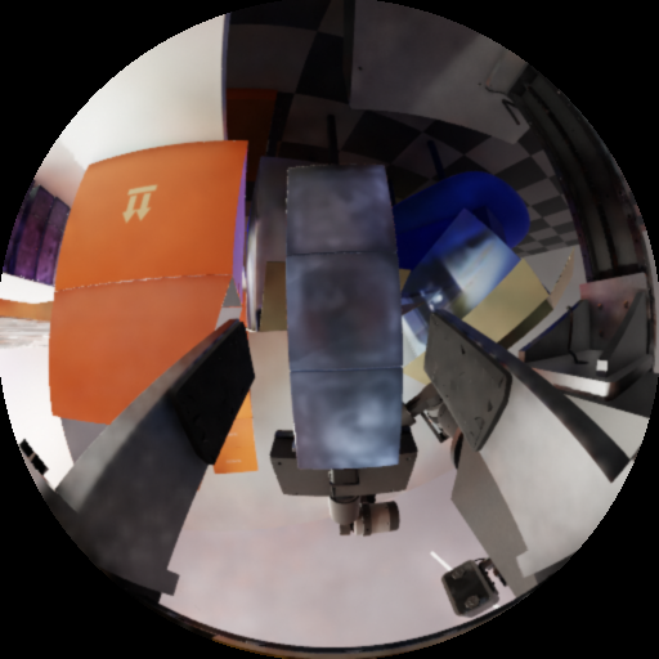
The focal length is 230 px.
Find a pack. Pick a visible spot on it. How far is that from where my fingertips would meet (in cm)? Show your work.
Where the fingertips would meet: at (339, 347), depth ≈ 8.1 cm
Pack: at (361, 422), depth ≈ 8.3 cm
Forward = object depth - fingertip depth = 8.3 - 8.1 = 0.2 cm
Right of the fingertips ≈ 0.9 cm
Down from the fingertips ≈ 3.0 cm
Total distance = √(forward² + right² + down²) = √(0.2² + 0.9² + 3.0²) = 3.1 cm
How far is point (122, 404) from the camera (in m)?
0.129
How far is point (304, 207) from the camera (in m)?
0.083
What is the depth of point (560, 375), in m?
0.131
